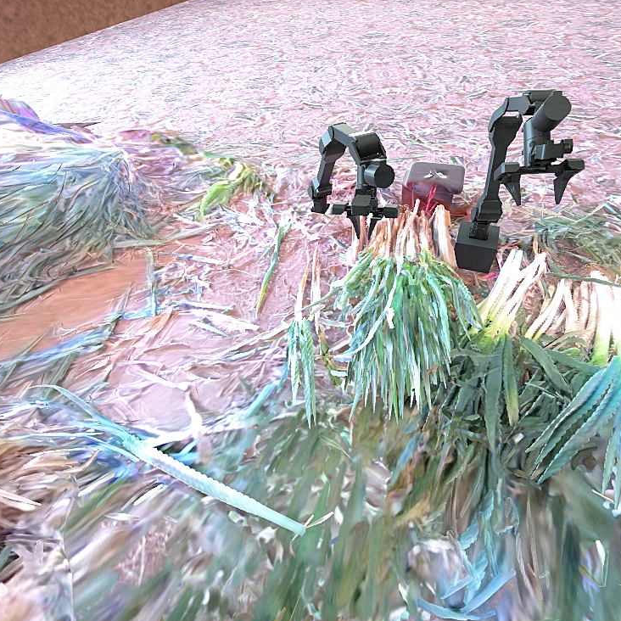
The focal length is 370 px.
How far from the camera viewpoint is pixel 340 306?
0.870 meters

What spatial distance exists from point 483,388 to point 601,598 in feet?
1.476

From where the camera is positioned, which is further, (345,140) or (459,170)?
(459,170)

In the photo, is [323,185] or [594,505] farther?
[323,185]

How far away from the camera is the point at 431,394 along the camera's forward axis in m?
1.019

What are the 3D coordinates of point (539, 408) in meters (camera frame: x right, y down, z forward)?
(0.552, 0.236, 0.889)

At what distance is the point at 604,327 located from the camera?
1060 millimetres

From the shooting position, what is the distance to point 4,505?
826 millimetres

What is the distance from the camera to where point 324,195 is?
1472 mm

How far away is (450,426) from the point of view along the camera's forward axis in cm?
91.4

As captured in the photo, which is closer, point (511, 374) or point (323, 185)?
point (511, 374)

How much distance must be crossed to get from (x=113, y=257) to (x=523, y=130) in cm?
155.4

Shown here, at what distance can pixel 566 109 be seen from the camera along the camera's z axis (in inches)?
31.28

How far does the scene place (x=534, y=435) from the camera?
871mm

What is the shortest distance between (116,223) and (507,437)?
164.0 cm

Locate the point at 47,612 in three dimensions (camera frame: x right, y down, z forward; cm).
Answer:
(-51.5, 59.0, 73.9)

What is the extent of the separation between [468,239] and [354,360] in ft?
2.390
